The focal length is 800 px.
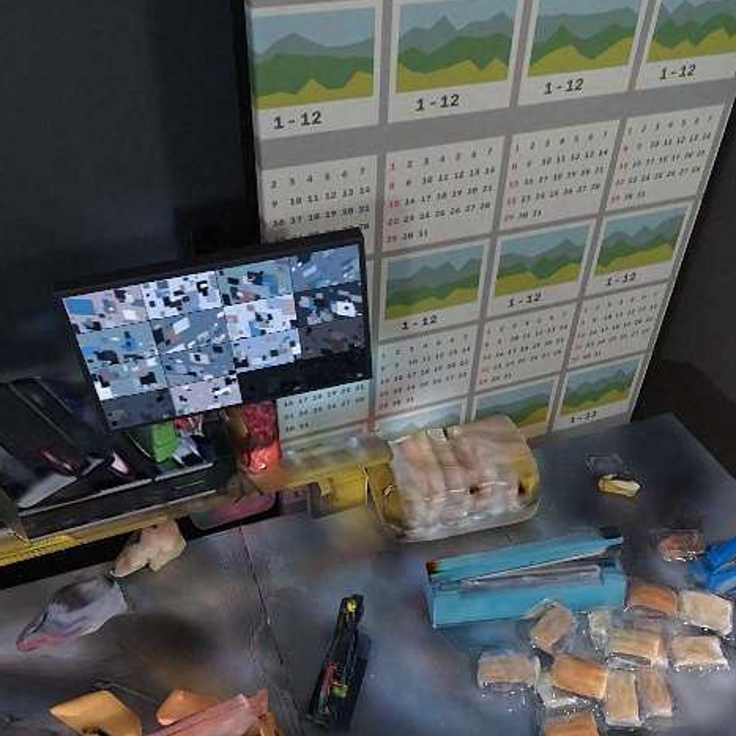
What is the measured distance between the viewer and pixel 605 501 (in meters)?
1.96

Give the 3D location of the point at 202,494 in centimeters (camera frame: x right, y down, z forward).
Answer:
(-34.5, 26.3, 166.7)

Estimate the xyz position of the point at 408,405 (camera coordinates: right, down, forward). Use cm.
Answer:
(9.4, 8.7, 183.8)

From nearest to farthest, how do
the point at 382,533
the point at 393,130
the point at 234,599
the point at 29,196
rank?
the point at 393,130 < the point at 29,196 < the point at 234,599 < the point at 382,533

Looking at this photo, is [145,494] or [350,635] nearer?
[350,635]

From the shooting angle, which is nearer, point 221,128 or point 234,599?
point 221,128

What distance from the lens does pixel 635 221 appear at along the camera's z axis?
174.7cm

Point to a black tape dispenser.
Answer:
[338,697]

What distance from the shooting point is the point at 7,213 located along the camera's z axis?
149.6 centimetres

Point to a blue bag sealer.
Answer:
(490, 591)

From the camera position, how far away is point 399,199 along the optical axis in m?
1.49

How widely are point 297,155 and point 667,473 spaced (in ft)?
4.21

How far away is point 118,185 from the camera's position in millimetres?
1540

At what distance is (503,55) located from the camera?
1387mm

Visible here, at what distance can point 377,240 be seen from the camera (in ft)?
5.00

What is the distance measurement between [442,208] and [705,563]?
95.0cm

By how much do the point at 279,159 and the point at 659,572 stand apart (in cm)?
123.2

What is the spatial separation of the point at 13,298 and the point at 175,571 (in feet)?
2.21

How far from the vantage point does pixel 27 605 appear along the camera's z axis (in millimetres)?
1696
